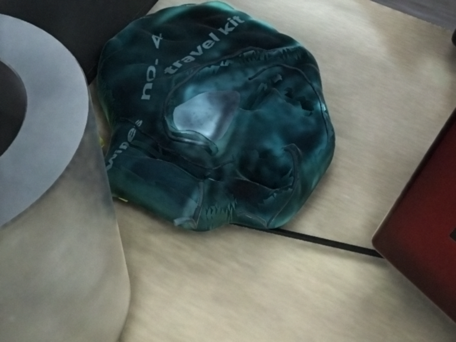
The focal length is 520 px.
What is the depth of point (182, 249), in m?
0.302
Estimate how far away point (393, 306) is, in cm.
29.0
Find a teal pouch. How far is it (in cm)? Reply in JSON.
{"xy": [252, 151], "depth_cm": 31.4}
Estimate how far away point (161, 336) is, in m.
0.272
